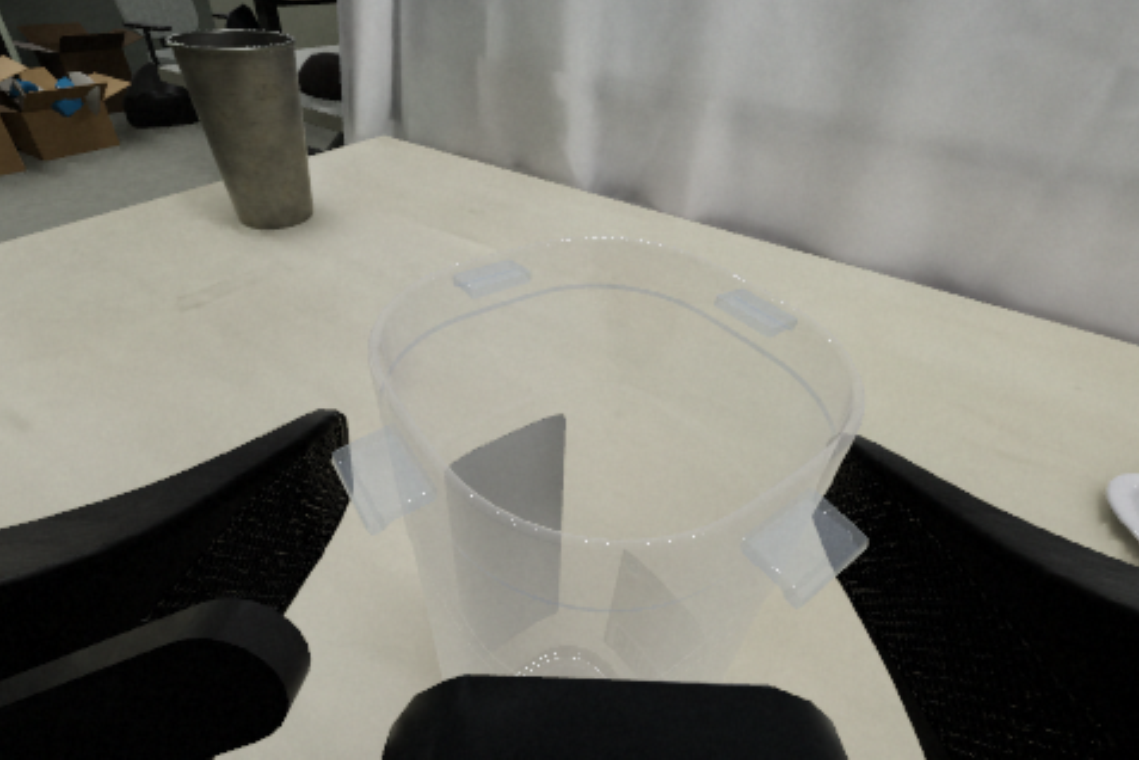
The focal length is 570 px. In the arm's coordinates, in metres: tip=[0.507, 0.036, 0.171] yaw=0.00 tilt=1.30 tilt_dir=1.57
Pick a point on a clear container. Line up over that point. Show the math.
Clear container: pixel (653, 443)
Going straight down, the gripper lands at: (557, 730)
Error right in the image ~ 0.020 m
Error up in the image ~ 0.026 m
Image right, in the arm's axes = (cos(yaw), sin(yaw)) = (cos(0.00), sin(0.00)) = (1.000, 0.000)
Image up, in the arm's axes = (-sin(yaw), cos(yaw)) = (0.000, 1.000)
Move = error right * image right + error up * image up = 0.020 * (1.000, 0.000) + 0.026 * (0.000, 1.000) = (0.020, 0.026) m
Goal = tip + move = (0.507, 0.036) + (0.020, 0.026) = (0.527, 0.062) m
Length of the move = sqrt(0.020**2 + 0.026**2) = 0.033 m
Lined up to begin with (within 0.02 m)? 0.033 >= 0.02, so no
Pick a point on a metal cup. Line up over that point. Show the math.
Metal cup: pixel (230, 72)
Going straight down, the gripper lands at: (557, 730)
Error right in the image ~ -0.261 m
Error up in the image ~ 0.353 m
Image right, in the arm's axes = (cos(yaw), sin(yaw)) = (cos(0.00), sin(0.00)) = (1.000, 0.000)
Image up, in the arm's axes = (-sin(yaw), cos(yaw)) = (0.000, 1.000)
Move = error right * image right + error up * image up = -0.261 * (1.000, 0.000) + 0.353 * (0.000, 1.000) = (-0.261, 0.353) m
Goal = tip + move = (0.507, 0.036) + (-0.261, 0.353) = (0.246, 0.389) m
Length of the move = sqrt((-0.261)**2 + 0.353**2) = 0.439 m
Lined up to begin with (within 0.02 m)? 0.439 >= 0.02, so no
